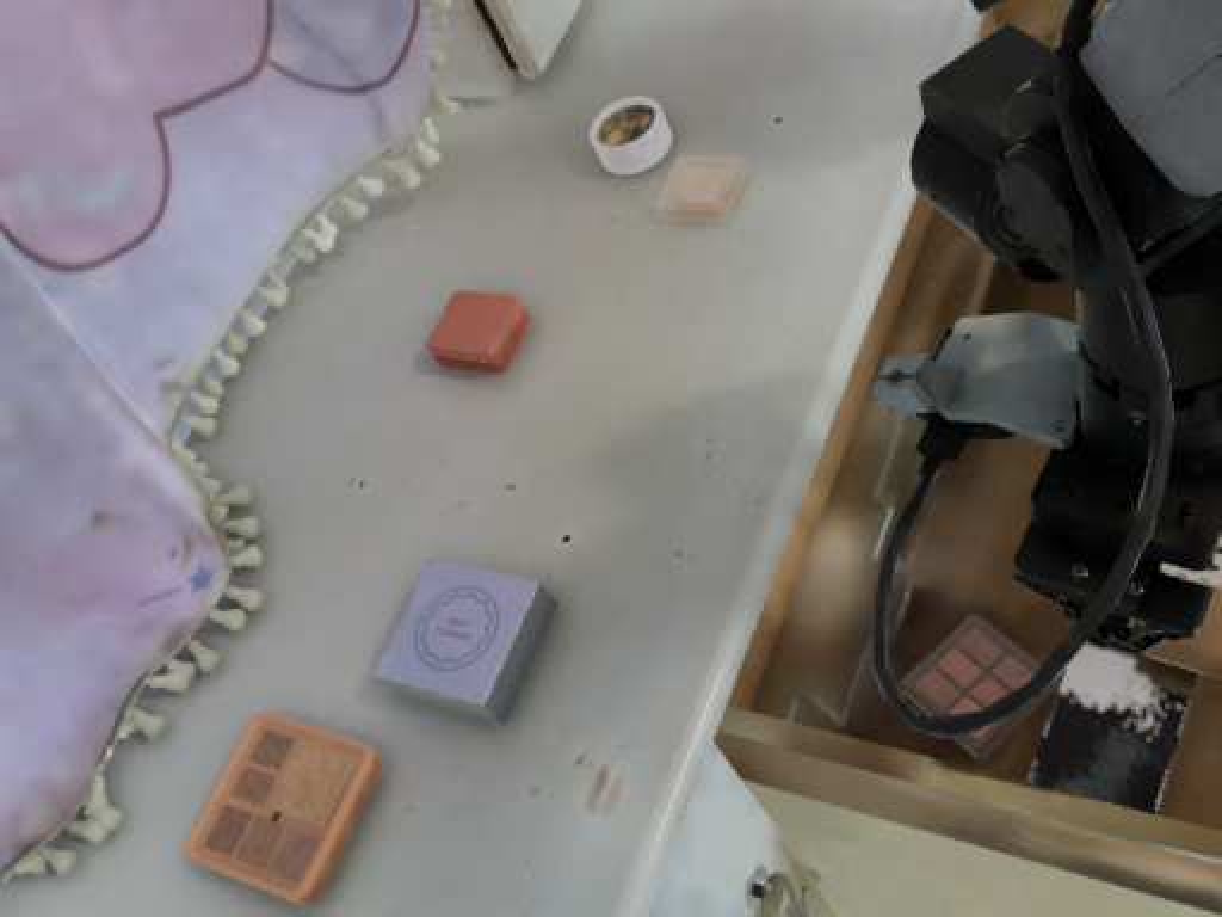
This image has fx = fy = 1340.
grip width for the lavender cosmetic box @ column 454, row 645: 68 mm
3D distance between the small translucent square compact @ column 707, row 187 and the peach square eyeshadow palette @ column 256, row 805: 399 mm
the small translucent square compact @ column 707, row 187 camera distance: 746 mm
the coral red blush compact @ column 488, row 318 observed depth: 738 mm
